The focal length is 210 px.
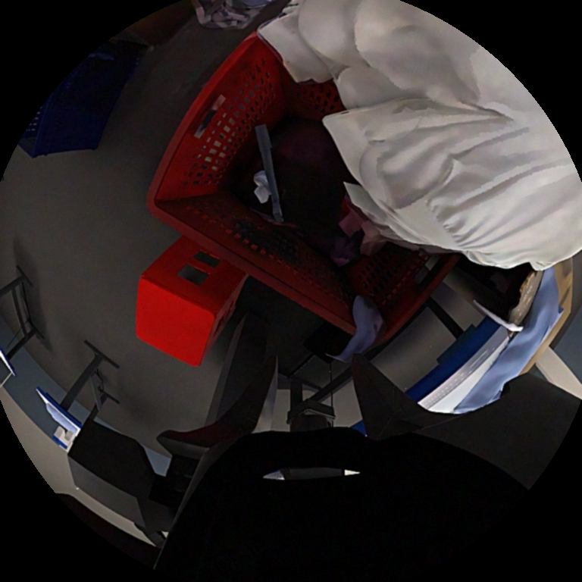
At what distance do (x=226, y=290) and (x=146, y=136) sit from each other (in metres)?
0.906

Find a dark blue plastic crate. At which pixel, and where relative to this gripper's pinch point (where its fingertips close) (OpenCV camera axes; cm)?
(96, 147), offset (-112.2, -85.9, 52.9)

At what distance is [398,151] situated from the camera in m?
0.167

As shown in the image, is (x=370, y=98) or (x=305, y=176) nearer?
(x=370, y=98)

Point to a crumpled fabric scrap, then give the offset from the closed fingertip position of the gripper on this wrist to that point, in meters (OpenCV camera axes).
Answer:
(260, 190), offset (-0.100, -0.320, 0.424)

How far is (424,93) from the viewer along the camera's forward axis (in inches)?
3.93

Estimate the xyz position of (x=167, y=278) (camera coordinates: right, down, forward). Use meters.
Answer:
(-0.396, -0.040, 0.606)

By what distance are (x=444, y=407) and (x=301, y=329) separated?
87.0cm

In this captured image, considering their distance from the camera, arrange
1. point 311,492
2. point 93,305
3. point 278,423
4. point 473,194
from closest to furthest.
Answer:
point 311,492, point 473,194, point 93,305, point 278,423

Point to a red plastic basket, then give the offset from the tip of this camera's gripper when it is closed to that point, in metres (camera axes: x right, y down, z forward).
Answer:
(314, 154), offset (0.045, -0.394, 0.353)

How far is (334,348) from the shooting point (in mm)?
1158

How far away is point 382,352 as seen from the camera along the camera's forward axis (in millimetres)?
909

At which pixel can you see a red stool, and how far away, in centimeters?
(172, 321), 61.7 centimeters

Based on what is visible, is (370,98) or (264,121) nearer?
(370,98)

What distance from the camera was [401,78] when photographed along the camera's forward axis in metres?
0.107

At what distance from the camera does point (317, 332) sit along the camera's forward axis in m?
1.146

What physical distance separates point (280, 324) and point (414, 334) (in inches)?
34.43

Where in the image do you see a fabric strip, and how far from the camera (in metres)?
(264, 143), 0.483 metres

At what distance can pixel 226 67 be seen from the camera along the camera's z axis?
0.219 m

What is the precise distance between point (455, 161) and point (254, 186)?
1.922ft

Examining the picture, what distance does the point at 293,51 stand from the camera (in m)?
0.168

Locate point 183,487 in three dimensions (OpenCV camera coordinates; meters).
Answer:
(-0.037, 0.067, 0.044)
